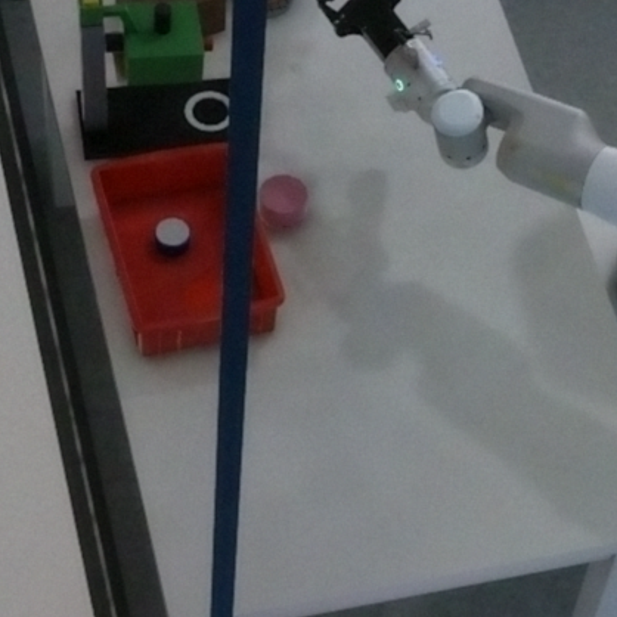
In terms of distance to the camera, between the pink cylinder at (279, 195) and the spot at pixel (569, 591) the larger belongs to the spot at pixel (569, 591).
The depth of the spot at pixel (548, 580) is 333cm.
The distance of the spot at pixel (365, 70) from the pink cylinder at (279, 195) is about 26cm.
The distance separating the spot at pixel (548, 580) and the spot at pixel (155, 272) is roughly 94cm.
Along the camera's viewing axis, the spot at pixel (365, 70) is 290cm out.
